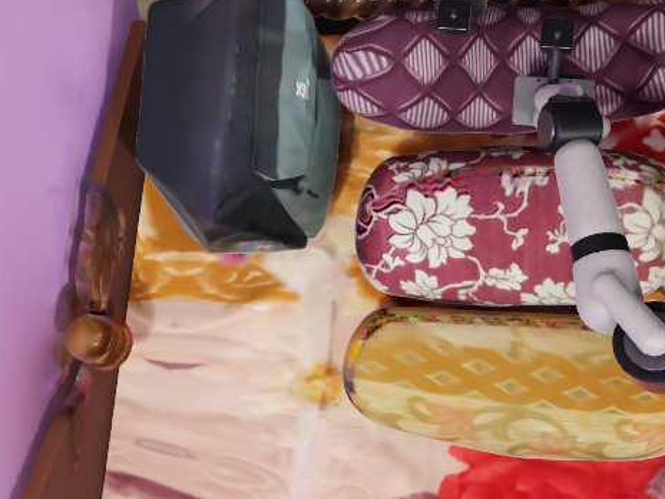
Input: distance camera the spot at [361, 496]
Give it in metres. A rough figure will do. Leave out the unit.
Output: 1.6
Input: closer one? the gold patterned bolster pillow at [562, 403] / the spot at [152, 420]
Output: gold patterned bolster pillow at [562, 403]
Input: Now find how far the spot at [525, 291] is from the dark grey angular block at [273, 177]. Give it in metres. A rough figure will do. Leave out the unit.
Output: 0.4
Input: Which is the more faraway one, the spot at [437, 363] or the spot at [148, 189]?
Output: spot at [148, 189]
Input: Give the depth of the dark grey angular block at [273, 177] relative to the camera. Give it in metres. A rough figure will do. Leave out the unit.
Output: 1.6
